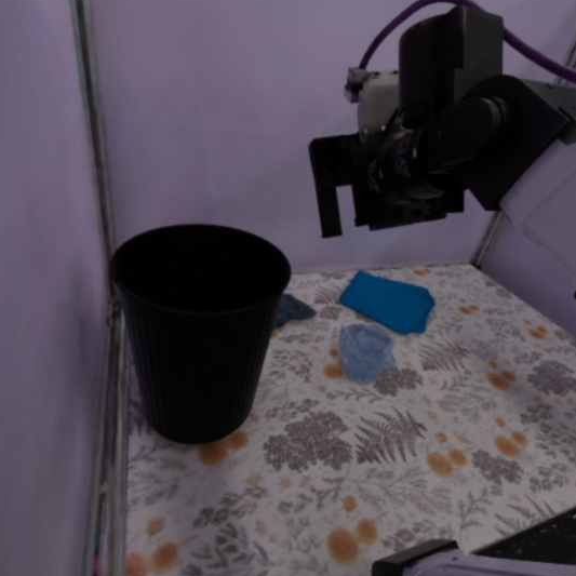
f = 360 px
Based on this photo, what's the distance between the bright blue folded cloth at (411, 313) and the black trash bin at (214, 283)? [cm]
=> 53.8
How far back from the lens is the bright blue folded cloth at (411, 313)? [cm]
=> 93.3
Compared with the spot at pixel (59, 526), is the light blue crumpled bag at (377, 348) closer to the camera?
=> no
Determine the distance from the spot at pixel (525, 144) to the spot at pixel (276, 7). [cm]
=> 71.4
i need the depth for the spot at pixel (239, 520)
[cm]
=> 49.4
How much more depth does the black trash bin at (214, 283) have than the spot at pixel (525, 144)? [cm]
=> 46.0
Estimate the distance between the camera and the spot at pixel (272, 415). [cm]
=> 63.5
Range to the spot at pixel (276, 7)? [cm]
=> 68.7
